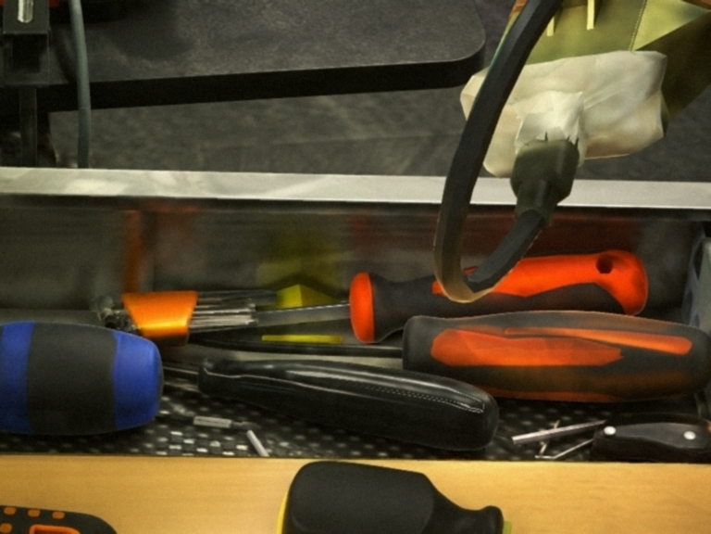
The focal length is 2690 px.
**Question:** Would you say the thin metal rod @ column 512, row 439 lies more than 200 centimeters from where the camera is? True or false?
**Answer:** False.

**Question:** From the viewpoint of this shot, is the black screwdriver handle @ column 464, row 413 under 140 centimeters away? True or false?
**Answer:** True.

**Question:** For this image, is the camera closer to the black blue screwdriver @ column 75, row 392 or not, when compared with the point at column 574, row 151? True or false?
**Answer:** False.

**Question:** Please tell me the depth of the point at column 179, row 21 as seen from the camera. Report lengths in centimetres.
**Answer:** 115.4 centimeters.

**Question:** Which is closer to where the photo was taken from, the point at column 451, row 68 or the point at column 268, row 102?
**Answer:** The point at column 451, row 68.

